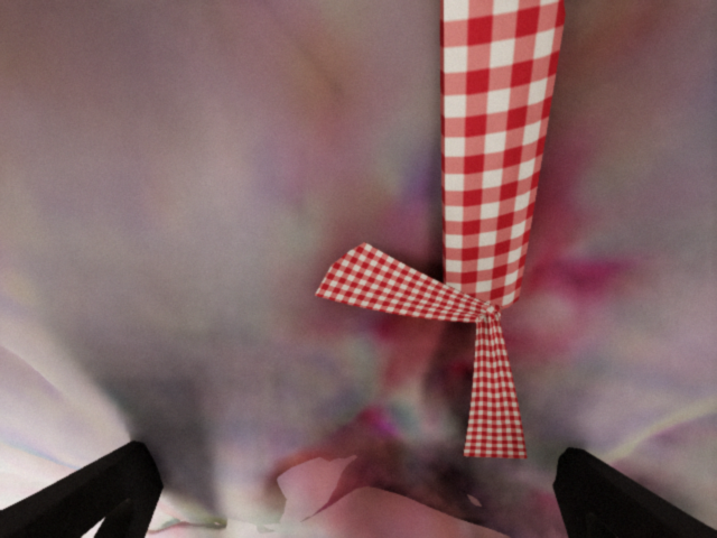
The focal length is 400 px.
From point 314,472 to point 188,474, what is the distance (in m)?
0.03

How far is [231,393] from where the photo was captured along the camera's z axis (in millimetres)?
80

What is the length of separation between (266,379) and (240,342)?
0.01 metres

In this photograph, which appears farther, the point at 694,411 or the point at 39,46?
the point at 694,411

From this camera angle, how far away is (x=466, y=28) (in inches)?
1.62

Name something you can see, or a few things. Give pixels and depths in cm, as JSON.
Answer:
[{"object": "red checked strap", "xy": [486, 102], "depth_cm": 4.6}]

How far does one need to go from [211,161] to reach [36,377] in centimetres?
7.9

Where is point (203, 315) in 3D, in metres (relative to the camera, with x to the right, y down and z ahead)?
(-0.027, 0.008, 0.069)

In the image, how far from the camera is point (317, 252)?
0.07 metres

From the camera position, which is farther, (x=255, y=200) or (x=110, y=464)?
(x=110, y=464)

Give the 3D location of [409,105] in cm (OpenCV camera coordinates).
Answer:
(0.6, -2.0, 4.9)

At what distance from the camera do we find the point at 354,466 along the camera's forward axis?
9.7 centimetres

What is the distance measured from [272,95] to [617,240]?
57mm

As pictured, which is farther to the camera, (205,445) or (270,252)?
(205,445)

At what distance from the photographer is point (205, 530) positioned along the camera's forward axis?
0.10m

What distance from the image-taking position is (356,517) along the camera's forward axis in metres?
0.09

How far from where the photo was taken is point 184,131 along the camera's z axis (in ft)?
0.16

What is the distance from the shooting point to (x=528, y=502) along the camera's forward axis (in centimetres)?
10.5
